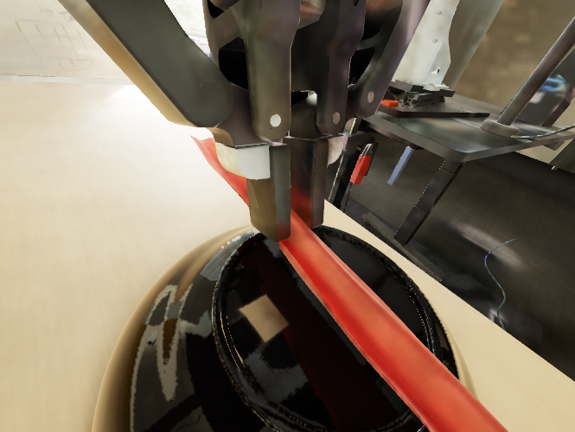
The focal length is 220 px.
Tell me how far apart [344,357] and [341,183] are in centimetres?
59.9

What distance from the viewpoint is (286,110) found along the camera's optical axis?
6.6 centimetres

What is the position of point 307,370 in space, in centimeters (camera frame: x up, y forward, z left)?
(-5.4, 7.6, -0.7)

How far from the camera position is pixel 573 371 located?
104.4 centimetres

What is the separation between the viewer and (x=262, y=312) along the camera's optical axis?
0.292 ft

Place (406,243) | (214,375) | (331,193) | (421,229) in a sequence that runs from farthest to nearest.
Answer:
(421,229), (406,243), (331,193), (214,375)

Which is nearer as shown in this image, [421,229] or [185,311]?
[185,311]

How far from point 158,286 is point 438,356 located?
0.130 m

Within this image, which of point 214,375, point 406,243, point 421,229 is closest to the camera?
point 214,375

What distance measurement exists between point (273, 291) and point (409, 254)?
148.4 centimetres

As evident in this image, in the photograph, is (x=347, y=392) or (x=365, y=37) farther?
(x=365, y=37)

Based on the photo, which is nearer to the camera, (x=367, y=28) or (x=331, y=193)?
(x=367, y=28)

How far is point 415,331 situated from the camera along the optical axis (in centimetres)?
9.6

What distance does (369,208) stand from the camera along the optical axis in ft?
6.084

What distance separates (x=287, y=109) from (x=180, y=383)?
9.4 cm

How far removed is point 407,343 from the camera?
63 millimetres

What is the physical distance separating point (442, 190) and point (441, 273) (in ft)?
1.590

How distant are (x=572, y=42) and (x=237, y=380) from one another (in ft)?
2.277

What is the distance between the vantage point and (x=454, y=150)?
331mm

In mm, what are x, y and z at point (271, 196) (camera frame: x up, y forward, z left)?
(7, 80, 6)

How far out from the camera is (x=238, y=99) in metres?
0.063

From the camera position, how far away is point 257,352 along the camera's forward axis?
0.077 m

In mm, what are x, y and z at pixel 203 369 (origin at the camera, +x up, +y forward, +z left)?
(-51, 73, 28)
